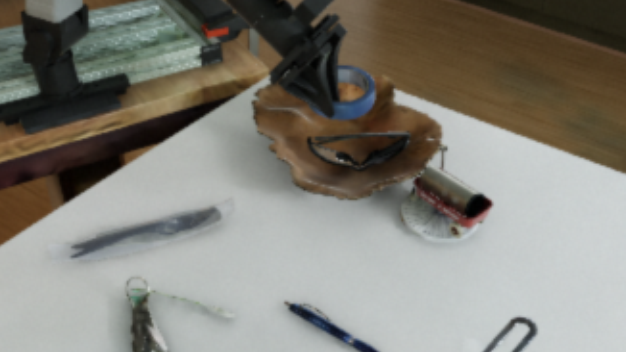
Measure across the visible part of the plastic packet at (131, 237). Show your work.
Physical size ≈ 22.4 cm
Edge pixels: (51, 258), (235, 210)
Size in pixels = √((235 − 51)² + (258 − 210)²) = 190 px
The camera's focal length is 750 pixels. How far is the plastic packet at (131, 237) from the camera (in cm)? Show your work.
Distance from the camera = focal length × physical size / size in pixels = 750 × 22.4 / 190 = 88.4 cm
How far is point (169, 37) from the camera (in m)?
1.325
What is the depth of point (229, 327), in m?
0.827
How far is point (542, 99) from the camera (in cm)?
263.2
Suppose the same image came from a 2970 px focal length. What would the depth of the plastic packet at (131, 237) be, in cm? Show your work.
Distance from the camera = focal length × physical size / size in pixels = 2970 × 22.4 / 190 = 350.1 cm
